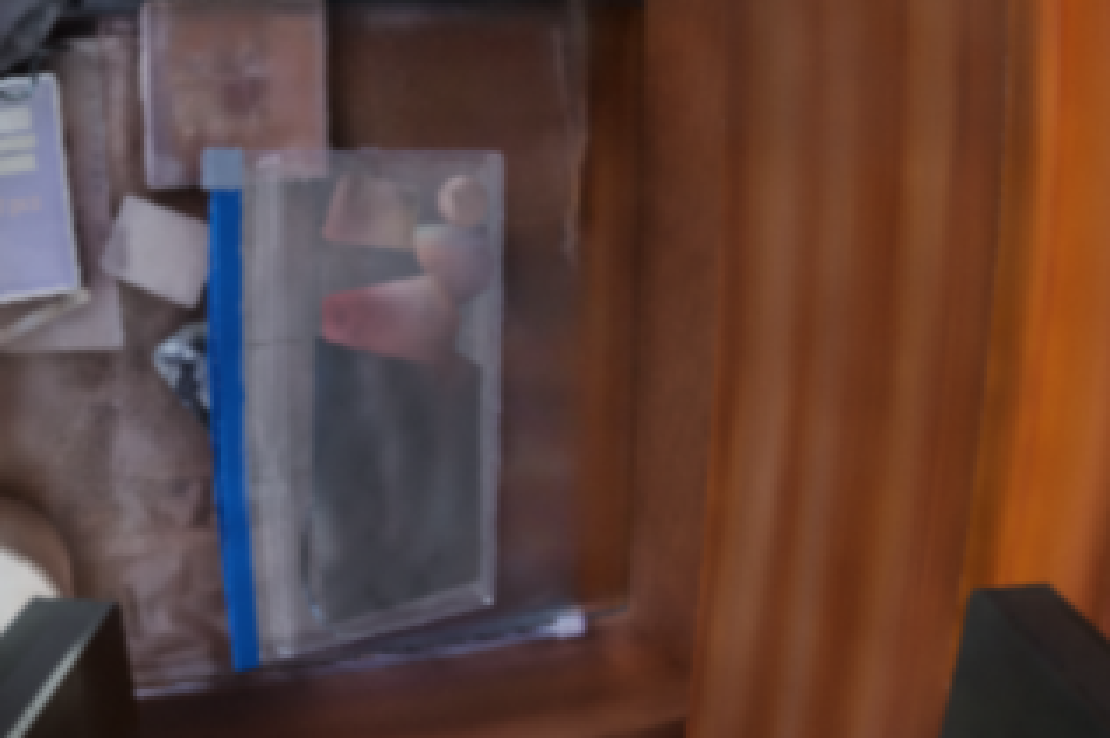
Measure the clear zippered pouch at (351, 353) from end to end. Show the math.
Physical size ≈ 19.0 cm
Endpoints: (351, 151), (351, 640)
Size in the image = 640 - 151 = 489 px
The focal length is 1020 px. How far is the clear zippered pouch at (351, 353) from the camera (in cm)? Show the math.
Distance from the camera = focal length * physical size / size in the image = 1020 * 19.0 / 489 = 39.6 cm
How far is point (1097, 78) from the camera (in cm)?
15.2
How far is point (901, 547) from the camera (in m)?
0.236
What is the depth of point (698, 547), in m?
0.407
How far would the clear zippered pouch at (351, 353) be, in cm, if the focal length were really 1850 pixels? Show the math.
Distance from the camera = focal length * physical size / size in the image = 1850 * 19.0 / 489 = 71.9 cm
